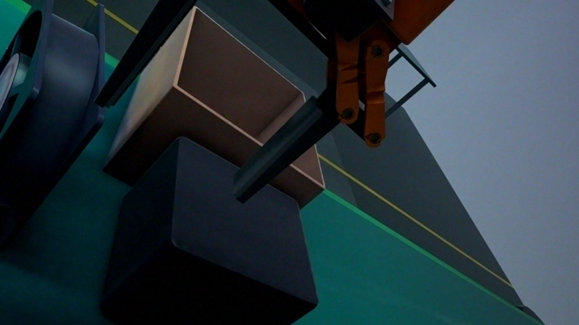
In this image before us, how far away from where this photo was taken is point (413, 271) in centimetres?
77.8

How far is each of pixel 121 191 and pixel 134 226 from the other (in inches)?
3.17

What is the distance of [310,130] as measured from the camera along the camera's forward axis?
0.683ft

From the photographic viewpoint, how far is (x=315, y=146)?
1.614ft

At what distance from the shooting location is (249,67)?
22.05 inches

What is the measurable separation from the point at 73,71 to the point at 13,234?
0.116 metres

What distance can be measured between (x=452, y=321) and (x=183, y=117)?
62.4 cm

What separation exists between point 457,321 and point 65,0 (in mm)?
1860

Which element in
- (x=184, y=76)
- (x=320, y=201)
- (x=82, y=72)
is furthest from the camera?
(x=320, y=201)

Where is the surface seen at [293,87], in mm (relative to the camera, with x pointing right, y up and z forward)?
(5, 101, 584)

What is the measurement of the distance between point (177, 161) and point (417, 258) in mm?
629

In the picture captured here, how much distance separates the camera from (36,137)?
24.3cm

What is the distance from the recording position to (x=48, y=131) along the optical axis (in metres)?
0.246

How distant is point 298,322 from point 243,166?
0.280m

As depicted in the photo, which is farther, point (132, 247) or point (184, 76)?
point (184, 76)

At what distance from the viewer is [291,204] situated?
41.6cm

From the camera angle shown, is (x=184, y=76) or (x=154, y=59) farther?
(x=184, y=76)

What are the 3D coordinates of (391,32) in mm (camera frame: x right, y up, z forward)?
(44, 56, 188)

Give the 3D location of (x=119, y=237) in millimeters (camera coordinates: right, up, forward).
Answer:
(-136, -60, 346)

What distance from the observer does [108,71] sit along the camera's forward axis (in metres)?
0.508

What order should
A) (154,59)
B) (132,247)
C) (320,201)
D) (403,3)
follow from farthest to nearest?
(320,201)
(154,59)
(132,247)
(403,3)

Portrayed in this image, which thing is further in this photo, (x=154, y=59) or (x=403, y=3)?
(x=154, y=59)

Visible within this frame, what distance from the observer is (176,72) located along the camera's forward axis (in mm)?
372
